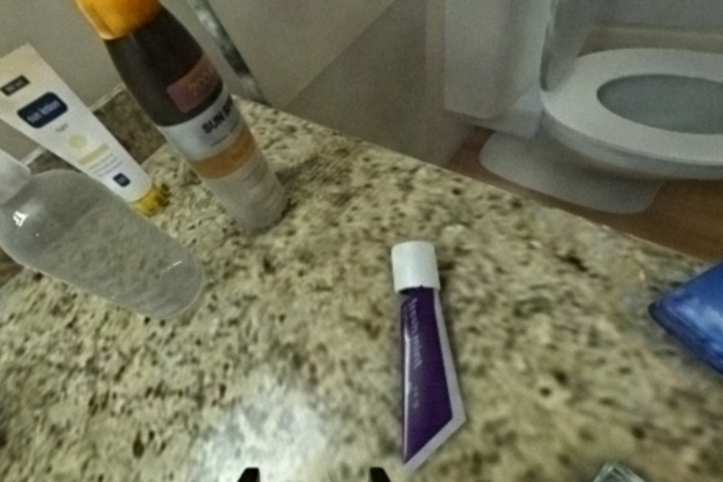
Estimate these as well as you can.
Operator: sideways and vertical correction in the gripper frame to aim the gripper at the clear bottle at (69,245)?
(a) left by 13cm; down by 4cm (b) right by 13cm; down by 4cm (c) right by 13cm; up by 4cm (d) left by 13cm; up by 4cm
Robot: (d) left by 13cm; up by 4cm
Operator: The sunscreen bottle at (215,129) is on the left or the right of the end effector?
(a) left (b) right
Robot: (a) left
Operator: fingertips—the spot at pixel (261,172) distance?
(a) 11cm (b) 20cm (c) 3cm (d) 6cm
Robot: (b) 20cm
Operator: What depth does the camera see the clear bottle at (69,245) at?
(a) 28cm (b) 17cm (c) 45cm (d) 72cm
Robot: (b) 17cm
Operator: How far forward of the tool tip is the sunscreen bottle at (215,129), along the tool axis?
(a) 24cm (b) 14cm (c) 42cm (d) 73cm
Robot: (b) 14cm
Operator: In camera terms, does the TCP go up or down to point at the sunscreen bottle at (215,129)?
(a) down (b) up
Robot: (b) up
